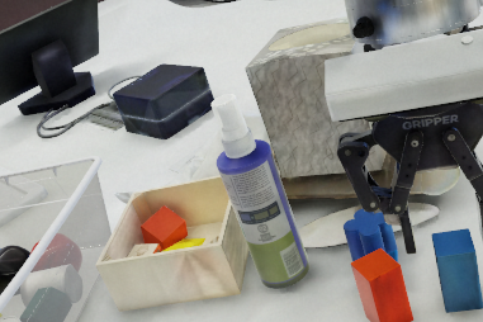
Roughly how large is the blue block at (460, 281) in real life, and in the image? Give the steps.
True size ≈ 6.6 cm
Edge pixels: (451, 230), (465, 310)
Size in pixels = sqrt((465 - 451)^2 + (310 - 230)^2) = 81 px
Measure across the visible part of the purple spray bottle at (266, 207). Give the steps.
True size ≈ 4.9 cm
Edge pixels: (237, 217), (287, 200)
Size in pixels = sqrt((287 - 237)^2 + (217 - 200)^2) = 53 px
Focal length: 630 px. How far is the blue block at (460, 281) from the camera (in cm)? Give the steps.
Depth = focal length * true size / size in pixels = 630 * 6.6 / 81 = 51.3 cm
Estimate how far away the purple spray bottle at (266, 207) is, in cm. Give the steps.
Depth = focal length * true size / size in pixels = 630 * 4.9 / 53 = 58.2 cm
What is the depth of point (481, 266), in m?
0.551
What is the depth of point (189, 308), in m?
0.618
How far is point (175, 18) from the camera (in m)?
1.657
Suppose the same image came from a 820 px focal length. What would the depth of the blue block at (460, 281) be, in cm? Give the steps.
Depth = focal length * true size / size in pixels = 820 * 6.6 / 81 = 66.8 cm
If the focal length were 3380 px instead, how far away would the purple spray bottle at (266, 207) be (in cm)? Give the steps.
Depth = focal length * true size / size in pixels = 3380 * 4.9 / 53 = 312.5 cm
